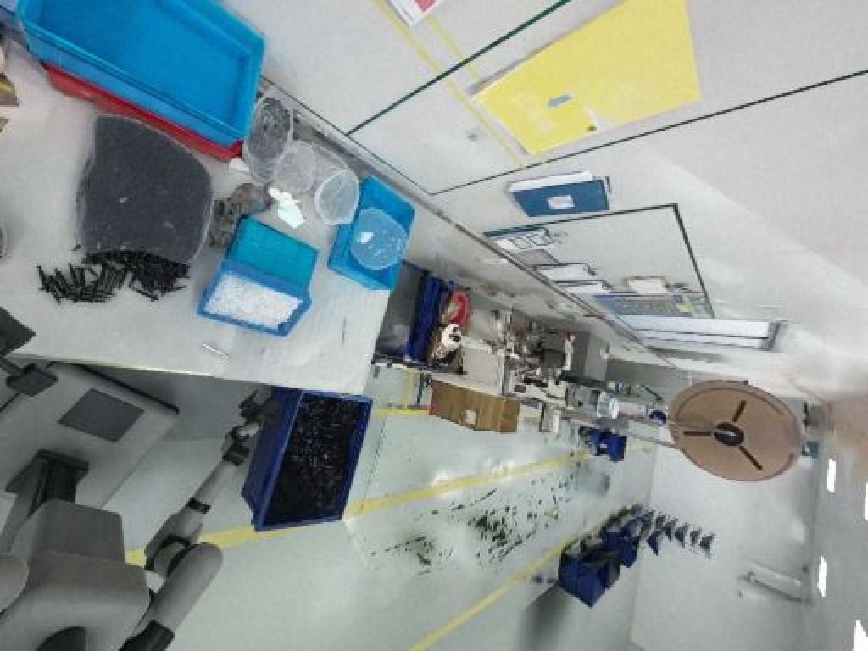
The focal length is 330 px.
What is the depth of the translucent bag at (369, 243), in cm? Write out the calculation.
Actual span ≈ 20.0 cm
Endpoints: (356, 257), (393, 220)
Span in pixels = √((393 - 356)² + (257 - 220)²) = 52 px
Depth = focal length × actual span / span in pixels = 330 × 20.0 / 52 = 126.9 cm
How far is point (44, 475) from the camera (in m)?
1.089
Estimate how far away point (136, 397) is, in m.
1.402
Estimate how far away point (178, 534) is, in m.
0.938
